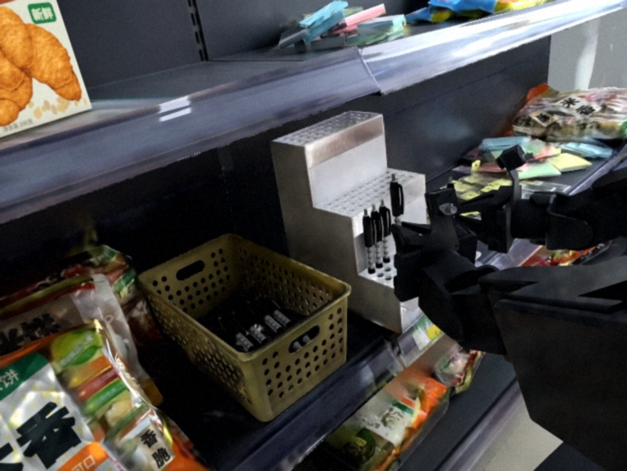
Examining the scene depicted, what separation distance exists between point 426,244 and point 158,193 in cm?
41.8

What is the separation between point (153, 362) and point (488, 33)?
631 millimetres

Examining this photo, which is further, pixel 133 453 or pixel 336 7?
pixel 336 7

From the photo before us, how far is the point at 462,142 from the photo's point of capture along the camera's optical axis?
129.5 cm

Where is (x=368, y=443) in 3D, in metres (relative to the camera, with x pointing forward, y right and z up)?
(0.789, 0.089, -0.336)

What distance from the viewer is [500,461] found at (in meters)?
0.995

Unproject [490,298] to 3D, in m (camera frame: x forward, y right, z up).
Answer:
(0.415, 0.150, -0.053)

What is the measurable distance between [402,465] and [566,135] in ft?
2.997

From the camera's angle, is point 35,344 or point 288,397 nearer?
point 35,344

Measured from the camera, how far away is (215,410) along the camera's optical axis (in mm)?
611

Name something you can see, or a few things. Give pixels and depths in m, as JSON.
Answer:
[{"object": "food bag", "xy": [39, 290], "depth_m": 0.581}, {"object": "plastic basket", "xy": [175, 324], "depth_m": 0.662}, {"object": "black pen", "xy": [395, 186], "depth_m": 0.613}]

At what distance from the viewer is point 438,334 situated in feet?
2.373

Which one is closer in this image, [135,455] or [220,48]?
[135,455]

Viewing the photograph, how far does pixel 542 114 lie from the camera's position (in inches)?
52.63

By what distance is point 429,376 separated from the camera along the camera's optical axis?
90.2 cm

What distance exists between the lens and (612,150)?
1.187m

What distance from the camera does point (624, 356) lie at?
0.616 ft

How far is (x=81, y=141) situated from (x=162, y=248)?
433 mm
